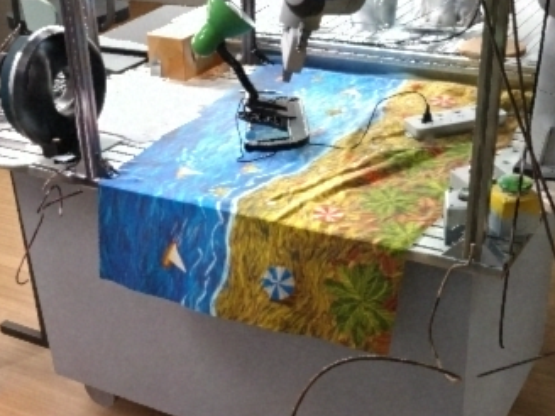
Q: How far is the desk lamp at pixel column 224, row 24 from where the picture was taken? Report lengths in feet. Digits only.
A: 6.3
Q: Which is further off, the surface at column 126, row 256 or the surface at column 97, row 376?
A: surface at column 97, row 376
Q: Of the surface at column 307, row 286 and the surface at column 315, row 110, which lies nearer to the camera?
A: surface at column 307, row 286
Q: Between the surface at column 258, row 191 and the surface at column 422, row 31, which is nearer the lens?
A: surface at column 258, row 191
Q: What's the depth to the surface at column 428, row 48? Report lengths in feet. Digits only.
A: 7.6
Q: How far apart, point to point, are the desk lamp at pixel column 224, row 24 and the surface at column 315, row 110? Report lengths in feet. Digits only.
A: 1.1
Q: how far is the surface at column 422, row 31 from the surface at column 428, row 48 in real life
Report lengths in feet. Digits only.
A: 0.4
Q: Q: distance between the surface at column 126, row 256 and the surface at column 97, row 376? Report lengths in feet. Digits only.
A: 1.7
